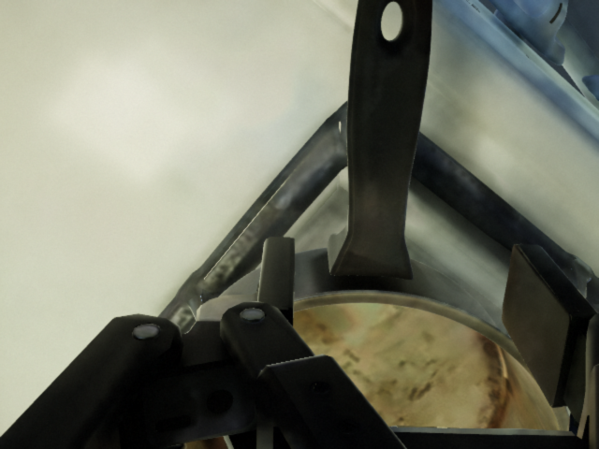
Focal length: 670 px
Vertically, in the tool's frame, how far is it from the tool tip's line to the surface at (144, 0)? Up by 5.8cm
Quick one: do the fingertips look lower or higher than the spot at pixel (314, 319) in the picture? Higher
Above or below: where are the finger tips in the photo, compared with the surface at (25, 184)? Below
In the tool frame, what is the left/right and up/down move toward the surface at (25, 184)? Left by 14.3cm; down by 1.9cm
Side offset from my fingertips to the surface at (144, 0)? Left by 8.5cm
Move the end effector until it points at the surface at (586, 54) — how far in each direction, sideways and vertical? Right by 15.6cm; up by 1.6cm
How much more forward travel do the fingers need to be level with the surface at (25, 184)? 12.5cm
